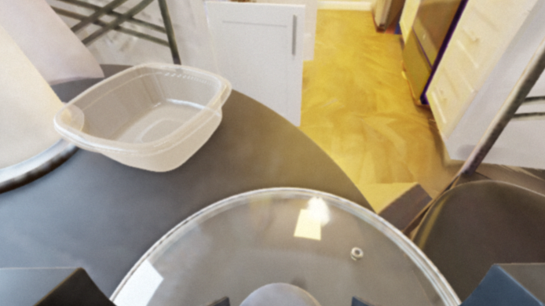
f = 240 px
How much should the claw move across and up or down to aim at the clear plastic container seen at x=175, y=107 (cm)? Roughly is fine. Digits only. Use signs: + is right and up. (-18, +8)
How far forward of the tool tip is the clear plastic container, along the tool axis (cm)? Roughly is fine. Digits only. 27
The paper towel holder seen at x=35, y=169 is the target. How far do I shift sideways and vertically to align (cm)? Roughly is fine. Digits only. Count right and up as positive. (-29, +3)
